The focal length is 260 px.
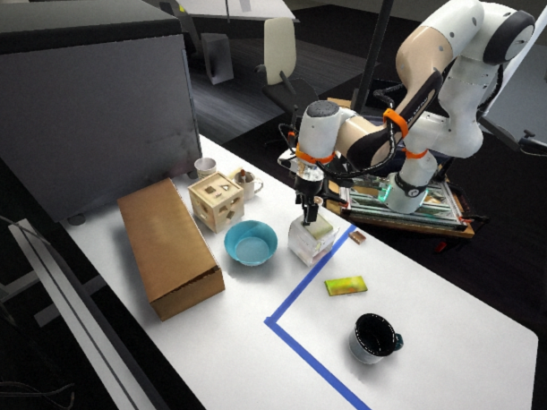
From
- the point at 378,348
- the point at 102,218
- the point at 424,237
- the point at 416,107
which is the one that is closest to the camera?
the point at 416,107

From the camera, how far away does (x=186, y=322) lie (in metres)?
0.75

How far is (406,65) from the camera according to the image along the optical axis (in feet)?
1.88

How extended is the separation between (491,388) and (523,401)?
71mm

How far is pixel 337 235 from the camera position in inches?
39.54

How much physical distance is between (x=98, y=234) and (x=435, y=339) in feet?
3.78

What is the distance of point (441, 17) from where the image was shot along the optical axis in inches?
21.59

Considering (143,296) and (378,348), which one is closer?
(378,348)

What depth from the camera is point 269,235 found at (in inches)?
36.55

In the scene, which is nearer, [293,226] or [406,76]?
[406,76]

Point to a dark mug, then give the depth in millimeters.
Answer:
(368, 338), 735 millimeters

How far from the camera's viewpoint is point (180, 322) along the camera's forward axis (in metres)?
0.75

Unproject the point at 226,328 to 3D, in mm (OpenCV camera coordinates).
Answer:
(-133, 351, 746)

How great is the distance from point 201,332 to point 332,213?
65.4 centimetres

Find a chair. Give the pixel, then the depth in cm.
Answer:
[285,89], 244.7 cm

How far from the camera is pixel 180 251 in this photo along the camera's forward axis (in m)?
0.75

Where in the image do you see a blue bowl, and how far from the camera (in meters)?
(255, 239), 0.967 meters

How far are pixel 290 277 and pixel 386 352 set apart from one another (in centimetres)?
33.9

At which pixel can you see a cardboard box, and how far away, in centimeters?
[172,268], 71.7 centimeters

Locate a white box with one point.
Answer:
[298,242]

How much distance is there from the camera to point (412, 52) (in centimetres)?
56.7

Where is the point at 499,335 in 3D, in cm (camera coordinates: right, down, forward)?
(67.2, 38.7, 77.7)

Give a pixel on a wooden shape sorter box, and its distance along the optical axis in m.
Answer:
(209, 217), 0.933 m
